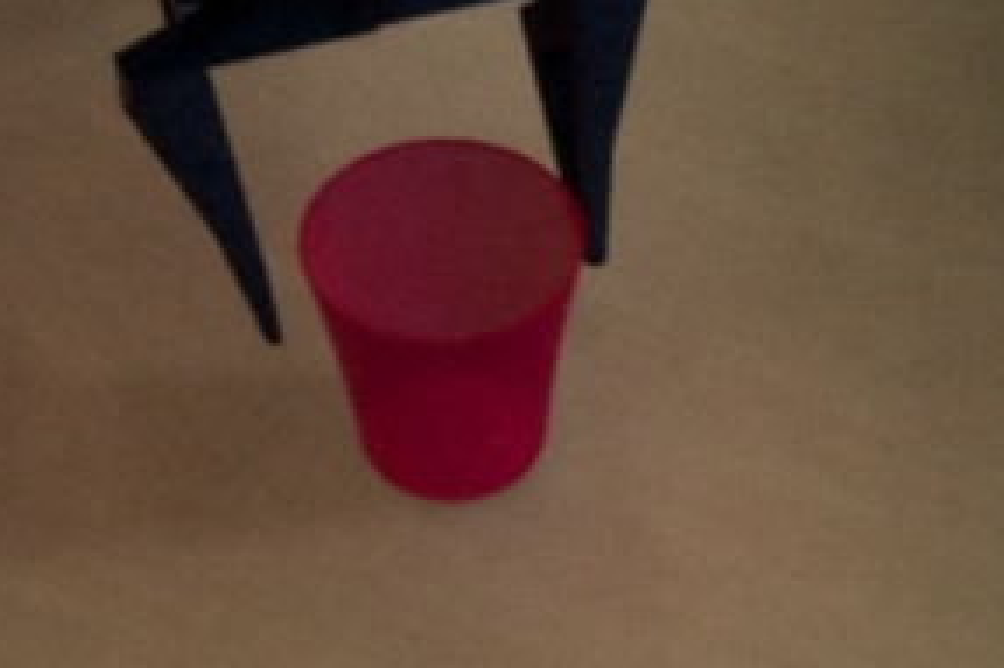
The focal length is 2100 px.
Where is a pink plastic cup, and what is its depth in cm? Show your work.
Location: (446, 271)
Opposite edges: (409, 143), (521, 478)
Apparent size = √((521 − 409)² + (478 − 143)²) = 353 px
Real size ≈ 10.0 cm
Distance from the camera = focal length × real size ÷ apparent size = 2100 × 10.0 ÷ 353 = 59.5 cm
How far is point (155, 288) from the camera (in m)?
0.664
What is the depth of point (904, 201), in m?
0.693
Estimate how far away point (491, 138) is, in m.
0.707
